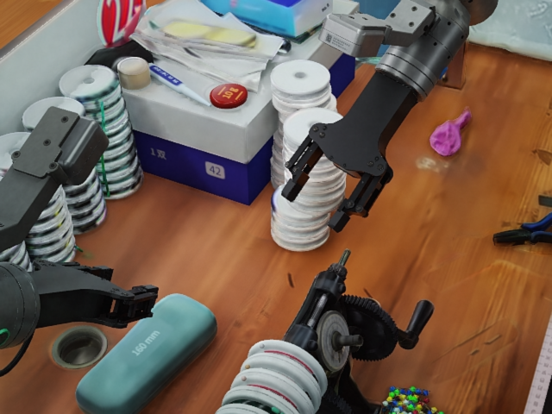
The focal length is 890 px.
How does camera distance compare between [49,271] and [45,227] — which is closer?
[49,271]

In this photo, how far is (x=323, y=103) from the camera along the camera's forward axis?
1.018 meters

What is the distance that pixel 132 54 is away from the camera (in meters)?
1.081

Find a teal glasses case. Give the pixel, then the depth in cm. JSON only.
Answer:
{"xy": [153, 360], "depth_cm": 85.1}

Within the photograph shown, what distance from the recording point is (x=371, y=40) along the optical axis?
736 mm

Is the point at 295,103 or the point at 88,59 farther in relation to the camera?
the point at 88,59

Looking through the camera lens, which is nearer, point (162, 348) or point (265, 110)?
point (162, 348)

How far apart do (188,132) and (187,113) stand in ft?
0.092

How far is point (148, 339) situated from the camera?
869 millimetres

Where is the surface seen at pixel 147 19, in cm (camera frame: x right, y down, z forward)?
(-16.3, -23.8, 112.5)

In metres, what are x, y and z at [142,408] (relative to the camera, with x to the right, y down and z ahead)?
(-0.126, 0.191, 0.841)

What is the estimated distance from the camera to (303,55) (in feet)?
3.623

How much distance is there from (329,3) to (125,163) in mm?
338

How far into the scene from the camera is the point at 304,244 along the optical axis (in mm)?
1011

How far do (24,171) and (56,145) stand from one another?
0.086 feet

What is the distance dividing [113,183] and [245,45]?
0.231m

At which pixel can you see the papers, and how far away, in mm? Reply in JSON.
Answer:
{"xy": [235, 62], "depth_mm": 1064}

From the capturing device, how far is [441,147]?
1141 millimetres

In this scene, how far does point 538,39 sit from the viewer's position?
1302 millimetres
